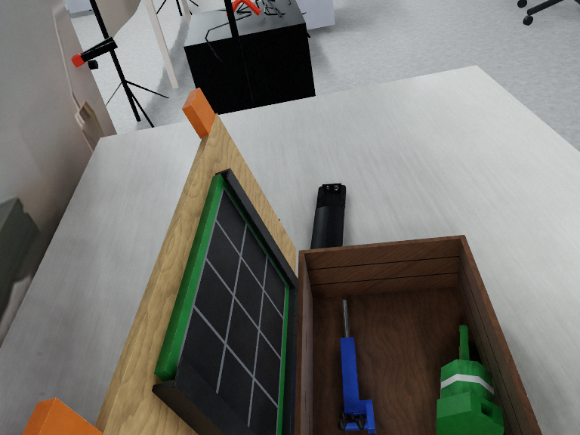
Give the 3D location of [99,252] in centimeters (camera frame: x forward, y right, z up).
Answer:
(60.3, -24.1, -4.4)

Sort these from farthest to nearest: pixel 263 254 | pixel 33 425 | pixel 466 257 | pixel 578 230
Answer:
pixel 578 230 > pixel 466 257 > pixel 263 254 > pixel 33 425

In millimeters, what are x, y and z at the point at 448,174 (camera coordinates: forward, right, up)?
(614, 204, 55)

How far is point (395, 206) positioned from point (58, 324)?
1.325 ft

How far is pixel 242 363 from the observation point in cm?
26.3

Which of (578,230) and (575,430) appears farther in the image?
(578,230)

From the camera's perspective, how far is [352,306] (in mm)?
461

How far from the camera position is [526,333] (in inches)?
16.28

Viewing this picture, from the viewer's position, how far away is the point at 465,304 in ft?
1.41

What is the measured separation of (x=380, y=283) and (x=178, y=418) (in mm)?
290

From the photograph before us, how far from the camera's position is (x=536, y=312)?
1.407ft

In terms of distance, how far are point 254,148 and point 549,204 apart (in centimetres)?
42.0

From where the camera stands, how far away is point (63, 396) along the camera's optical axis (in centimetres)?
44.0

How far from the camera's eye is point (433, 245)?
42.9 centimetres

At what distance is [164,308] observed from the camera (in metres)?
0.22

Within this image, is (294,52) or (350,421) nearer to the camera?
(350,421)

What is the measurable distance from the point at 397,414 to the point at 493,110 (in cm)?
52.6
